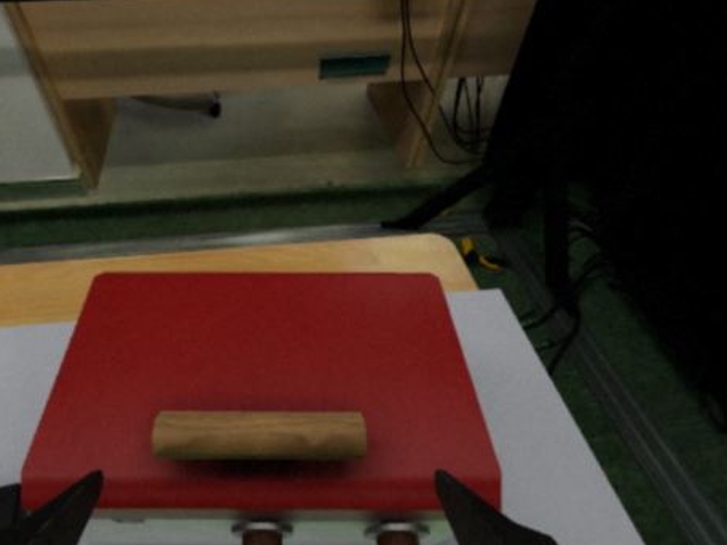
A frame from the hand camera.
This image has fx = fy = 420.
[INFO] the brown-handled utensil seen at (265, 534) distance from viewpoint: 17.8 centimetres
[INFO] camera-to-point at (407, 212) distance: 145.4 centimetres
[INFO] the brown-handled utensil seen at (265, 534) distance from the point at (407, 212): 132.5 centimetres
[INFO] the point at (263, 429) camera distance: 15.1 centimetres
